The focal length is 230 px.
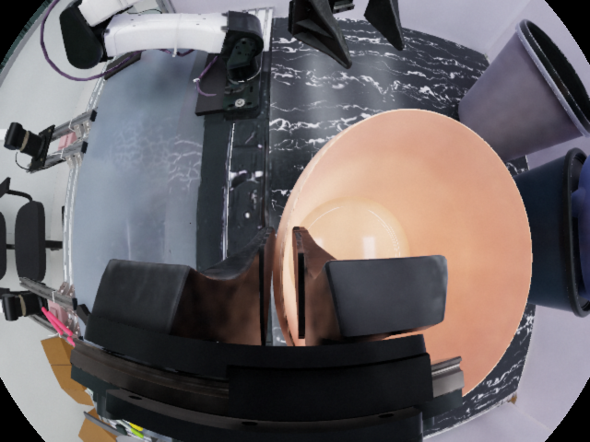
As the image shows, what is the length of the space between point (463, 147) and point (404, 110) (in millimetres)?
82

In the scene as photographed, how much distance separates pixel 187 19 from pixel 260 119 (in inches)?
9.19

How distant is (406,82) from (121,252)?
72.4cm

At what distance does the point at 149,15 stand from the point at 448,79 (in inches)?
25.95

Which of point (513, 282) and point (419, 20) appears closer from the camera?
point (513, 282)

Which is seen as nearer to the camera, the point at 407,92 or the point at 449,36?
the point at 407,92

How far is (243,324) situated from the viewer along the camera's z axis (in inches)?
2.85

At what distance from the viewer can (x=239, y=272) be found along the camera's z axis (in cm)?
7.4

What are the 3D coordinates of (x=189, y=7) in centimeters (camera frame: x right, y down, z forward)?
(-30.3, -61.2, 40.5)

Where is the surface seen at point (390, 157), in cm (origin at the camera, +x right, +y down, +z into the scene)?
(10.2, -6.8, 22.5)

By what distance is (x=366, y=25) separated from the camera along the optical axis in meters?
0.440

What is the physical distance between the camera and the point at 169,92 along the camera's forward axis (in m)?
0.419

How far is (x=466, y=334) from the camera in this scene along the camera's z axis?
0.174 metres

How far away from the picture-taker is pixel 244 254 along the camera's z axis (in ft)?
0.315

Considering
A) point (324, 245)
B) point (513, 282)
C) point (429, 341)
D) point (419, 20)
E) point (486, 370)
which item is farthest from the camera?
point (419, 20)

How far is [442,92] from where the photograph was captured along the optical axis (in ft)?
1.360

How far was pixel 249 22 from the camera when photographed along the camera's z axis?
0.267m

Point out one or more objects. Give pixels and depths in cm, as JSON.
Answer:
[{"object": "grey bucket", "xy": [520, 126], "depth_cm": 24.6}]
